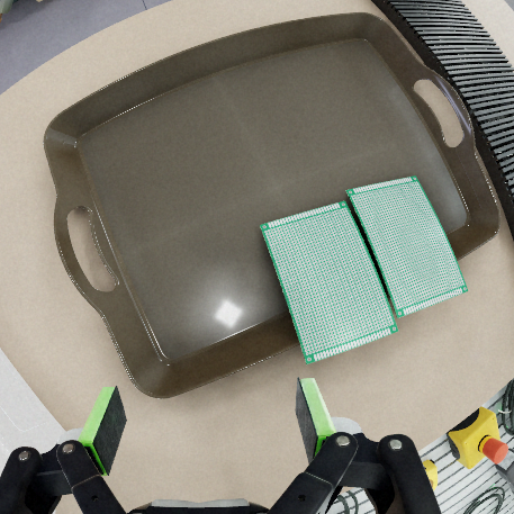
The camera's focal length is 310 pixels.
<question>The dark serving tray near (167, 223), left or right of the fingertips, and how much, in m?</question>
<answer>0.040 m to the left</answer>
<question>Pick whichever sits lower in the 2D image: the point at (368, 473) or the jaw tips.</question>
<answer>The point at (368, 473)</answer>
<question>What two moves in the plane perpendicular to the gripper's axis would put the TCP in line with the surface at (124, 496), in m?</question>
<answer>0.098 m to the left, then 0.204 m down</answer>
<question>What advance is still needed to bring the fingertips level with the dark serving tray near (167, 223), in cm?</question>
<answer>14.0 cm</answer>
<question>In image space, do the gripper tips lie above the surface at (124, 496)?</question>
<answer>Yes</answer>
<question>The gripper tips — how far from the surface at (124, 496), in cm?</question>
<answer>23.2 cm</answer>
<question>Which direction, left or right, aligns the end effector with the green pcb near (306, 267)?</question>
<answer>Right</answer>
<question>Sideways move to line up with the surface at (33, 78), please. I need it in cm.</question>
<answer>22.4 cm to the left</answer>
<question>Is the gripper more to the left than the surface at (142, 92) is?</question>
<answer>No</answer>
